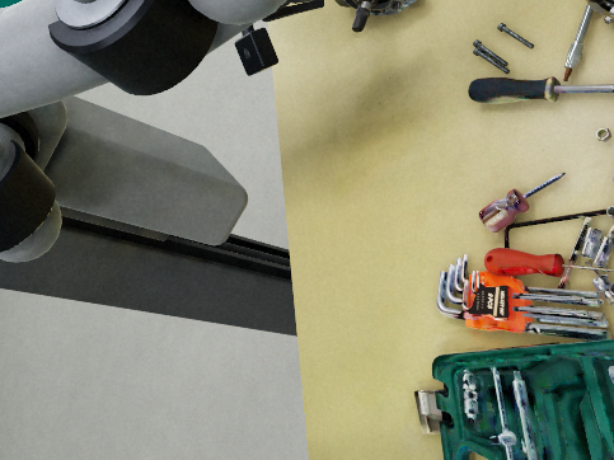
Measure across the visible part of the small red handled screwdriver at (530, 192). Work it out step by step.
True size ≈ 8.4 cm
Edge pixels: (483, 224), (561, 172)
Apparent size = √((561 - 483)² + (224 - 172)²) = 94 px
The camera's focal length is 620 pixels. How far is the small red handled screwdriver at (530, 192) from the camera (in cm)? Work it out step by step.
Depth = focal length · true size / apparent size = 620 · 8.4 / 94 = 55.4 cm
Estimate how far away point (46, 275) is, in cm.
76.5
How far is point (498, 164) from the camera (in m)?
0.629
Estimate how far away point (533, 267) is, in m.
0.553
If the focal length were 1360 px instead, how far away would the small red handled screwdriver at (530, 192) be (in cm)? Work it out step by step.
Depth = focal length · true size / apparent size = 1360 · 8.4 / 94 = 121.5 cm
